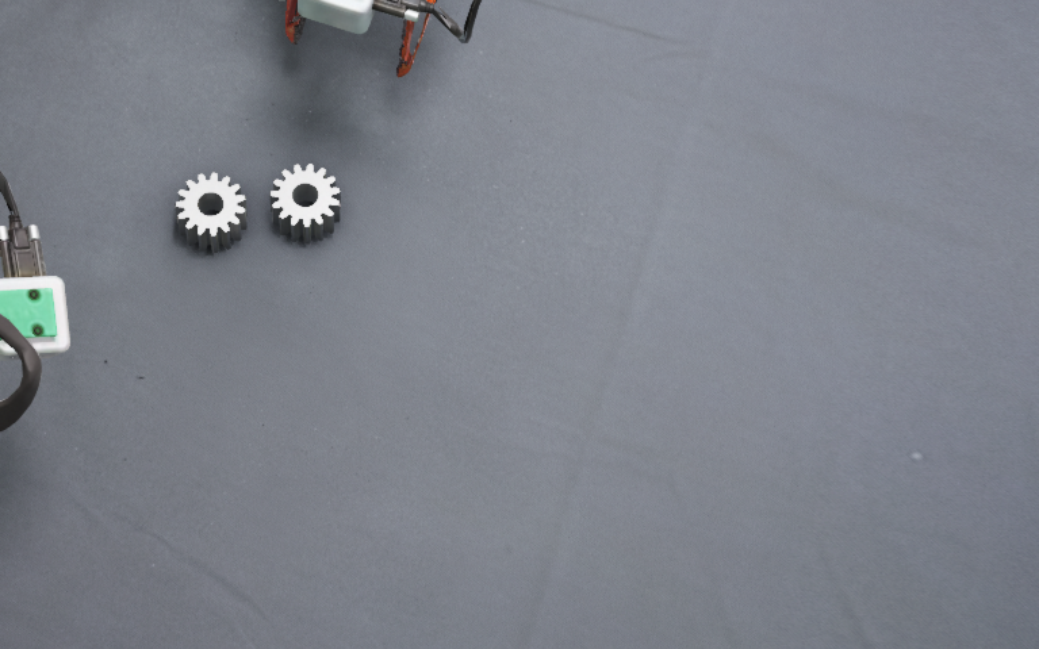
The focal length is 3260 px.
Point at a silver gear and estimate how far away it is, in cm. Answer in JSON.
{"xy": [190, 200], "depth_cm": 194.3}
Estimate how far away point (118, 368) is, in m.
1.93
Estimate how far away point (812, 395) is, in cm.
193.9
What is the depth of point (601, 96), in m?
2.01
